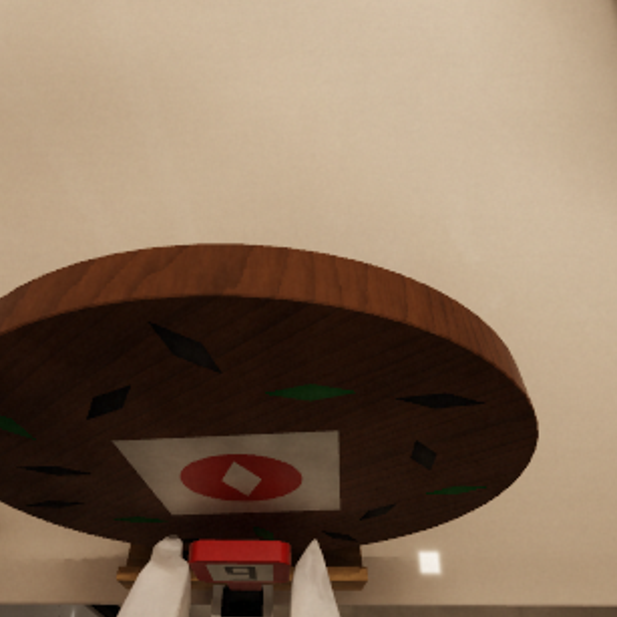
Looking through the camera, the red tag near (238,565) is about 0.12m away.
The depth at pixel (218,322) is 0.07m.
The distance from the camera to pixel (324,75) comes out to 0.30m.
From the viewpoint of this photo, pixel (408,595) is 0.20m away.
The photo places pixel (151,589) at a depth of 0.12m.
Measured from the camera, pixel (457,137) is 0.29m away.
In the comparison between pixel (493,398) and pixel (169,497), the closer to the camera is pixel (493,398).
